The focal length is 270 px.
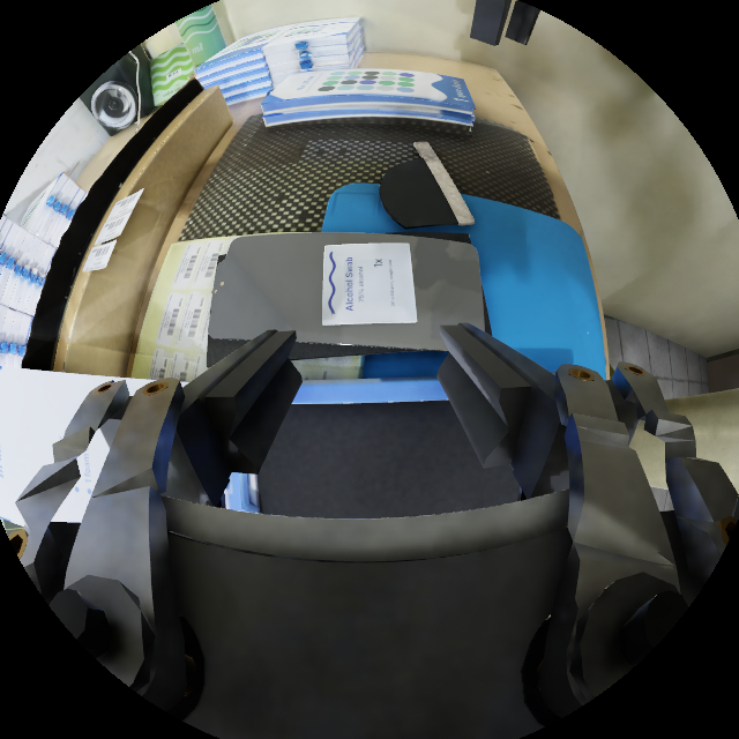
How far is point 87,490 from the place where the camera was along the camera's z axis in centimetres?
8.7

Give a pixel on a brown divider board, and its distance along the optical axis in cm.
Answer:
[171, 162], 15.0 cm

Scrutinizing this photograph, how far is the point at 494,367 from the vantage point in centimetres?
6.0

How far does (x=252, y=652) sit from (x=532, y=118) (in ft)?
2.354

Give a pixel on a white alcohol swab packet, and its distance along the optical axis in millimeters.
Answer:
[351,277], 149 millimeters

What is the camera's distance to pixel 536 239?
164 mm

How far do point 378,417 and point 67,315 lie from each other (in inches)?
8.78

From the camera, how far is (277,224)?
0.172 meters

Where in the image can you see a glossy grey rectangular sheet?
[255,280]

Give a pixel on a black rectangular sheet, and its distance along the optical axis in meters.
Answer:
(305,352), 0.147 meters

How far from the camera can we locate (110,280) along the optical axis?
5.08 inches

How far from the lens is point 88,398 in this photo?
3.8 cm

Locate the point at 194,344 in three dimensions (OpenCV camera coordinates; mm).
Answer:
(-115, -16, 155)

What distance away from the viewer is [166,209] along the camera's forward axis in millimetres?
168

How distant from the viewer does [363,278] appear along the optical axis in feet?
0.489

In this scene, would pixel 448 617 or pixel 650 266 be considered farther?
pixel 650 266

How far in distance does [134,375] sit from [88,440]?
0.600 ft

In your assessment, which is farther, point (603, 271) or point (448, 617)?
point (603, 271)

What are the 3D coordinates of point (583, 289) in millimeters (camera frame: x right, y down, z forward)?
(162, -61, 157)

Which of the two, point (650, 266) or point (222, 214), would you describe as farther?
point (650, 266)
